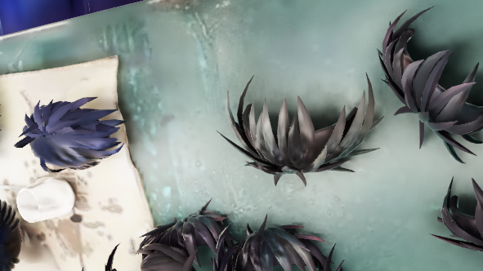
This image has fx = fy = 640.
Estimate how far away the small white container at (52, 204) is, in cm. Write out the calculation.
True size ≈ 3.7 cm
Edge pixels: (18, 206), (72, 192)
Apparent size = sqrt((72 - 18)^2 + (206 - 192)^2) = 56 px
Distance from the camera = focal length * true size / apparent size = 640 * 3.7 / 56 = 42.3 cm
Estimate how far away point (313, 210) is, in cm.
31.9
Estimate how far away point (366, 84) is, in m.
0.287
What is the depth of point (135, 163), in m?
0.388
